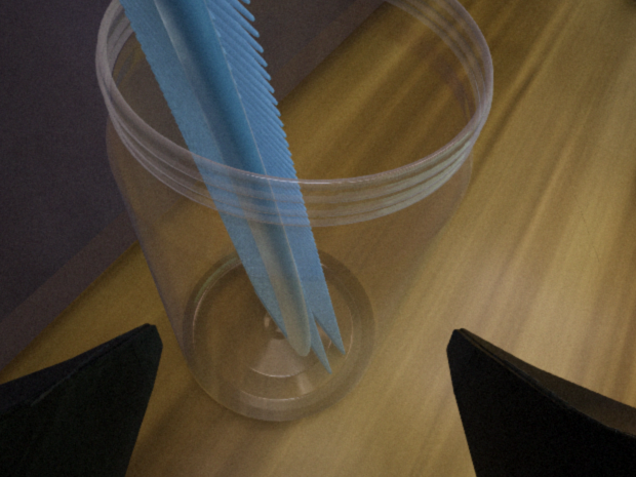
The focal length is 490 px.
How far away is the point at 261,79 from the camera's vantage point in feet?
0.305

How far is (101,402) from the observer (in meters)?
0.110

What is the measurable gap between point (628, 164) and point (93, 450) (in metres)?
0.340

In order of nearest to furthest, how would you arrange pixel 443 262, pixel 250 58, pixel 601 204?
pixel 250 58 → pixel 443 262 → pixel 601 204

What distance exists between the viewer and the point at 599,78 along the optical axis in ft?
1.199

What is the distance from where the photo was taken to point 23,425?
3.24 inches

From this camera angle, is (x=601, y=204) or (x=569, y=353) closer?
(x=569, y=353)

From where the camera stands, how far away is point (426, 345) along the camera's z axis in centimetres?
23.6

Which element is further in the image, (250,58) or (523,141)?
(523,141)

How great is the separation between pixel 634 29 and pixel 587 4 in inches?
1.73

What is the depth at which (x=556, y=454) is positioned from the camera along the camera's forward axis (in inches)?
3.42

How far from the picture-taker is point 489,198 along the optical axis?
0.291m

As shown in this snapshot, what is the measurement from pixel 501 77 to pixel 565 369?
0.707ft

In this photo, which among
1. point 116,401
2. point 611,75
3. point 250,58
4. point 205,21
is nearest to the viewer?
point 205,21

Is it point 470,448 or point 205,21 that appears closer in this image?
point 205,21

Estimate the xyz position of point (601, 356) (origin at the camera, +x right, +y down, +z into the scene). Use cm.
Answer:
(14.0, 5.8, 24.2)

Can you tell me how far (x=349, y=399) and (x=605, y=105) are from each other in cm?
28.5

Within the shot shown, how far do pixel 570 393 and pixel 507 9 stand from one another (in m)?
0.397

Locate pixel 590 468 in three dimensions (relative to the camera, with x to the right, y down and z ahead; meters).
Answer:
(0.043, 0.036, 0.077)

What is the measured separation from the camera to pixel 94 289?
0.236 m

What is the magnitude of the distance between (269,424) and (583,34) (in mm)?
386

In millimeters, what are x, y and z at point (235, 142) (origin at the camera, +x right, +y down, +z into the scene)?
(-13, -15, 78)

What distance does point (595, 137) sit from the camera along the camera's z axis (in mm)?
329
